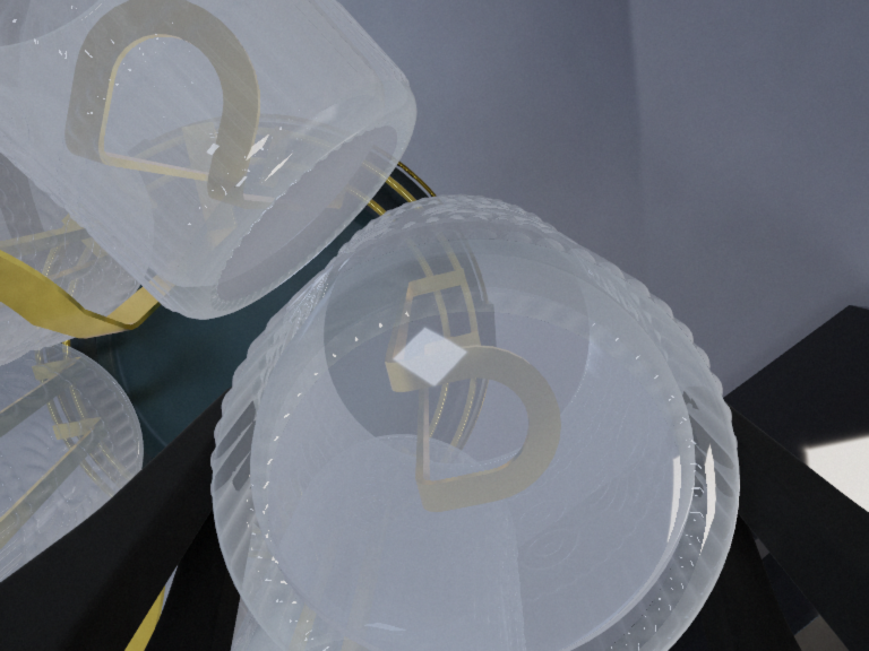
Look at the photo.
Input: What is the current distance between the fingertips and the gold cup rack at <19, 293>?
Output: about 3.7 inches
